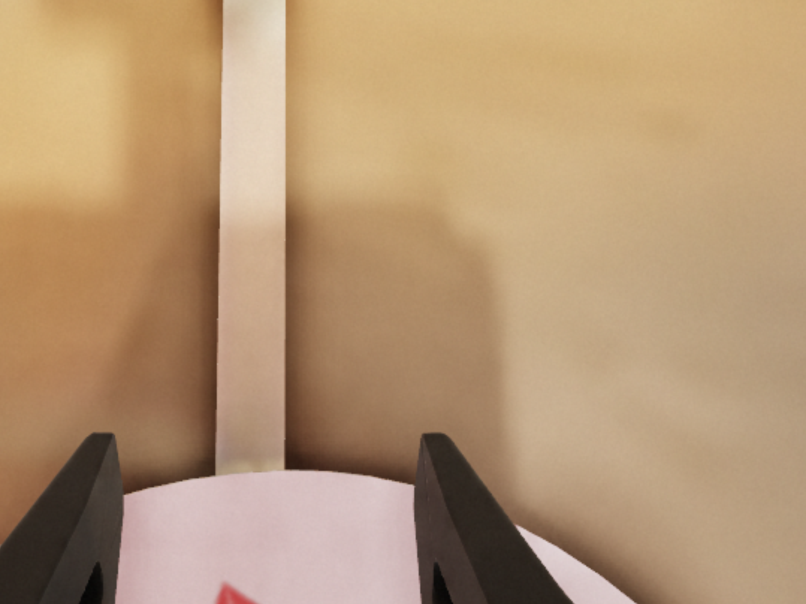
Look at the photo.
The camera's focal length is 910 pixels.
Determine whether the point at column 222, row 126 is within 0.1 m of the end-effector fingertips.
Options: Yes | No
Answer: Yes
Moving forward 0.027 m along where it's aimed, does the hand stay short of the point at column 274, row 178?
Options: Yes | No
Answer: Yes
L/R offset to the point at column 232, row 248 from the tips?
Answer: left: 0.006 m
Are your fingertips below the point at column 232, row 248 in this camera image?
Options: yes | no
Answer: yes
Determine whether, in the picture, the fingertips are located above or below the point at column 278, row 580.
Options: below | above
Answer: above
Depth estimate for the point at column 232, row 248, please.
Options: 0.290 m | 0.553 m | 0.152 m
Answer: 0.152 m
